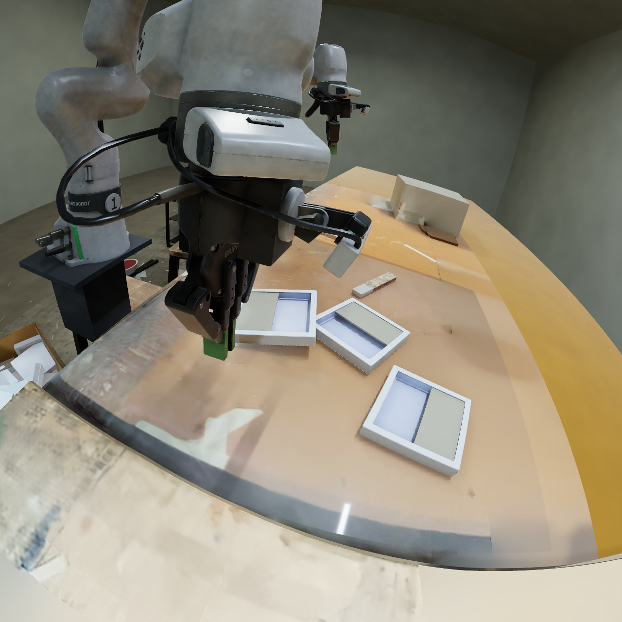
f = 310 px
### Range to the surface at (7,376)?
Approx. 47.3 cm.

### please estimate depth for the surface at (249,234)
Approx. 20.4 cm.

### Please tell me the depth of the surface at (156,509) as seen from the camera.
Approx. 19.6 cm.

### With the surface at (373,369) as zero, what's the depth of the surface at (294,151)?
Approx. -27.5 cm.

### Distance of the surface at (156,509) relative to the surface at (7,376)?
Approx. 65.8 cm.

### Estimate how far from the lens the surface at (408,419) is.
Approx. 34.7 cm.

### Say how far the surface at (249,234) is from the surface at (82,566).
Approx. 29.1 cm.

